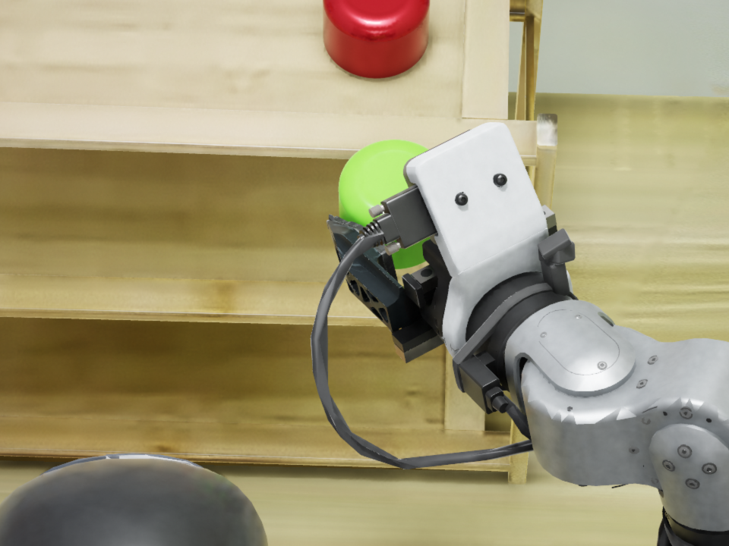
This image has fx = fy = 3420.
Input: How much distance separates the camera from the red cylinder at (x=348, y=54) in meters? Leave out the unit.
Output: 1.7
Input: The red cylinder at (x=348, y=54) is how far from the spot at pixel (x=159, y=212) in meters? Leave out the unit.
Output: 0.2
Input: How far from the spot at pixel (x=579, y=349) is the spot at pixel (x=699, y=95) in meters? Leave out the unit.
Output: 0.6
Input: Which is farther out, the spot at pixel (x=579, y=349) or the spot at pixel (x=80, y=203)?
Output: spot at pixel (x=80, y=203)
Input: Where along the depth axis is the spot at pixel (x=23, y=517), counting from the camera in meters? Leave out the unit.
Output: 1.2
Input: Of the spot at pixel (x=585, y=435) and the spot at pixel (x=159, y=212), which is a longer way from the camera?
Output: spot at pixel (x=159, y=212)
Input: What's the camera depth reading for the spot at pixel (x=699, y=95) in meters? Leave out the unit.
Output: 2.0
